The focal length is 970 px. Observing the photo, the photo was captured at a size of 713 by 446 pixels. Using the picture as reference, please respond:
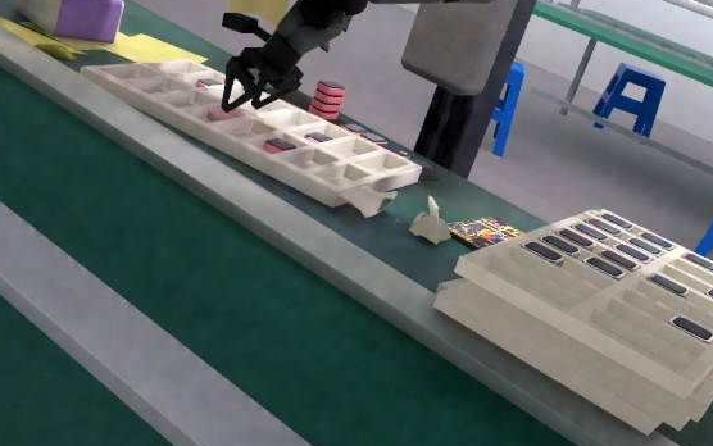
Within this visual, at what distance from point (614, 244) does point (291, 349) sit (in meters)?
0.566

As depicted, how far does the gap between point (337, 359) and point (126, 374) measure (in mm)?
253

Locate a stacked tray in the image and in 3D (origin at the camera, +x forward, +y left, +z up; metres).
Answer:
(581, 350), at (1.030, -0.238, -0.135)

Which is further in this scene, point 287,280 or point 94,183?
point 94,183

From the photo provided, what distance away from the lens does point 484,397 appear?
40.02 inches

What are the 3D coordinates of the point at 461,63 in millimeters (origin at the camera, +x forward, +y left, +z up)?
(1899, -203, 310)

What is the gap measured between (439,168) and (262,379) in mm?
942

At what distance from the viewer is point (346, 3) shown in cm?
147.6

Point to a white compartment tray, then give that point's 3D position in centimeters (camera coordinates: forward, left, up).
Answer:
(336,160), at (153.8, 3.2, 9.8)

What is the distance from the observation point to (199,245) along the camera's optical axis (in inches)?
44.76

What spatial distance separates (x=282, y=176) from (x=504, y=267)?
43.2 cm

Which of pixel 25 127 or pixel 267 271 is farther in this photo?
pixel 25 127

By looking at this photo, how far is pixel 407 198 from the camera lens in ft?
5.108

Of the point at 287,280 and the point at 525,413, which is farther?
the point at 287,280

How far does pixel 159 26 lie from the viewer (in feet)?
6.941

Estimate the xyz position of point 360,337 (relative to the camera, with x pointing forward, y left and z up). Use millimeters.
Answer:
(1052, -5, -125)

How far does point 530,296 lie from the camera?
1.043m

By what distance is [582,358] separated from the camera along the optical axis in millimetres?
1030

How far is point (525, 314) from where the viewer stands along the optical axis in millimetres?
1057

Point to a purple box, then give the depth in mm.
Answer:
(78, 3), 1755 mm
